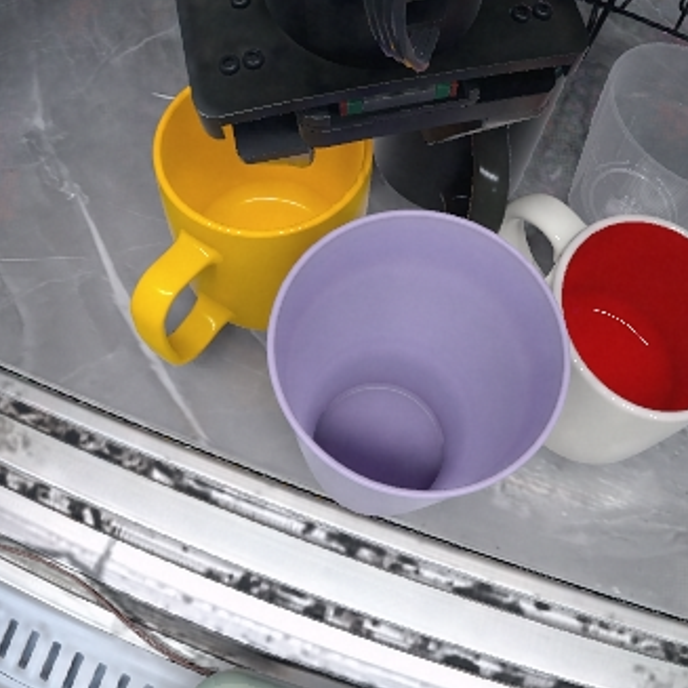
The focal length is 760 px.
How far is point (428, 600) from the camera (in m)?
0.305
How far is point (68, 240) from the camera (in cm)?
37.0
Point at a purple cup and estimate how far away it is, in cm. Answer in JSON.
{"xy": [466, 390], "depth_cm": 29.4}
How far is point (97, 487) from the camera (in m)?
0.323
